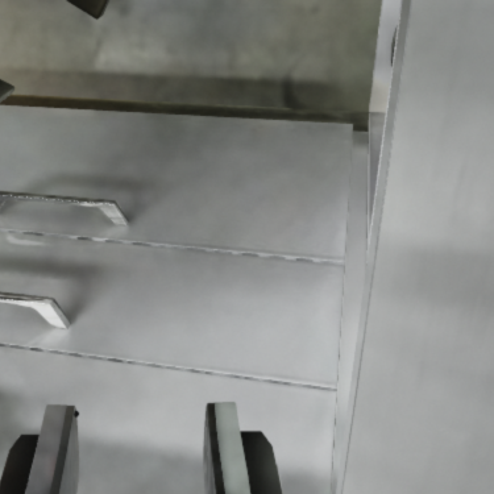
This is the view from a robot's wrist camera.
Relative to the gripper, the spot at column 439, row 74 is on the right.
From the hand's current position, the spot at column 418, row 299 is to the right.
The approach-axis offset between the TCP and the spot at column 439, row 74 is 8.6cm.
